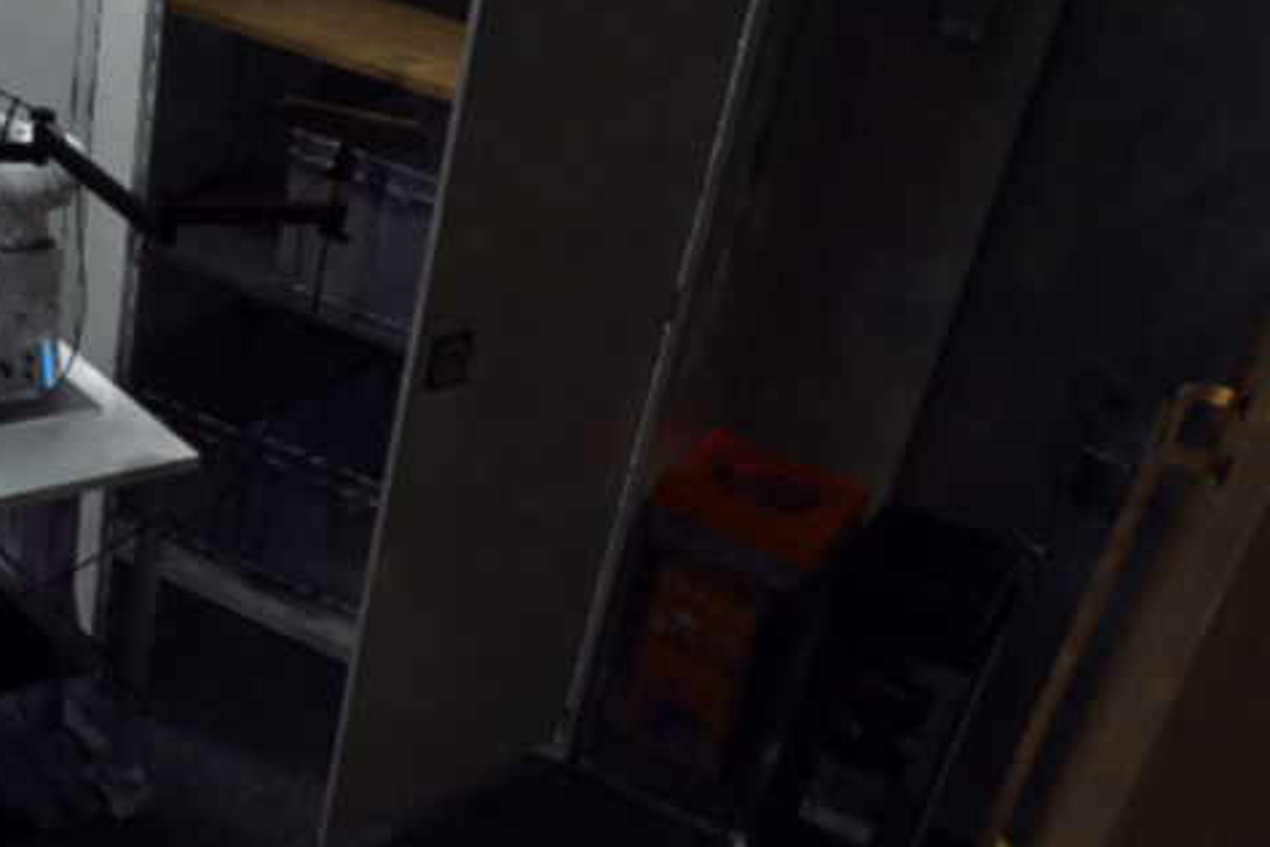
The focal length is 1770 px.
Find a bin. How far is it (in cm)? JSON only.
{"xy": [848, 708], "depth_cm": 320.4}
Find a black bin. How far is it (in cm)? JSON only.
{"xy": [858, 561], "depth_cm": 308.8}
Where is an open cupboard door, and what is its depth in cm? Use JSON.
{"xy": [577, 242], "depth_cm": 280.4}
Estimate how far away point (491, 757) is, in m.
3.424
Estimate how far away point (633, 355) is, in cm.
307.4
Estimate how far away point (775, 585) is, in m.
3.164
